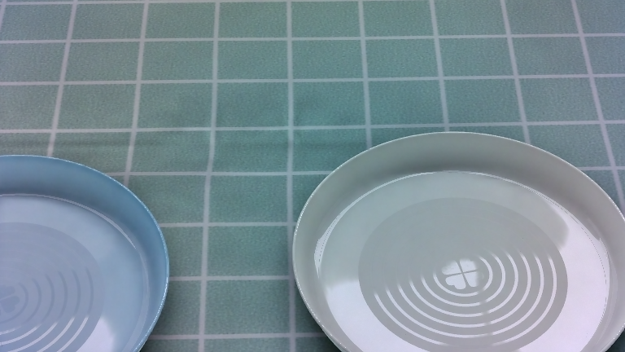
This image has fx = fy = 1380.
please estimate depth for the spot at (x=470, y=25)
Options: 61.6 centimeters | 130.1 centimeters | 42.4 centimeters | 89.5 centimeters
89.5 centimeters
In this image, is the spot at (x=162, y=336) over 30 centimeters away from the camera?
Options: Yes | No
Yes
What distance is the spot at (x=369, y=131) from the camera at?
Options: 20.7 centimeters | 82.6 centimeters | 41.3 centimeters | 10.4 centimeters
82.6 centimeters
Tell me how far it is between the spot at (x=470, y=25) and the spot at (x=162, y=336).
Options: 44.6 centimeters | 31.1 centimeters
31.1 centimeters
